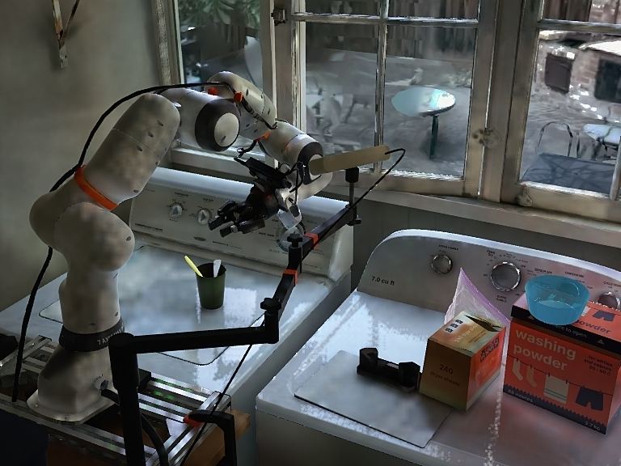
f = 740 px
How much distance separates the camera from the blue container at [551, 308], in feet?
4.5 feet.
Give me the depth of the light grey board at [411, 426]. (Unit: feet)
4.8 feet.
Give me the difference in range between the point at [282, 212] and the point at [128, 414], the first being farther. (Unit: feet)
2.3 feet.
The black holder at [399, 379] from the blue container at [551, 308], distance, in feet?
1.2 feet.
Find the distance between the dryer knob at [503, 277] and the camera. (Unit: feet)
5.8 feet.
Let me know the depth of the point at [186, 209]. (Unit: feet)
7.1 feet.
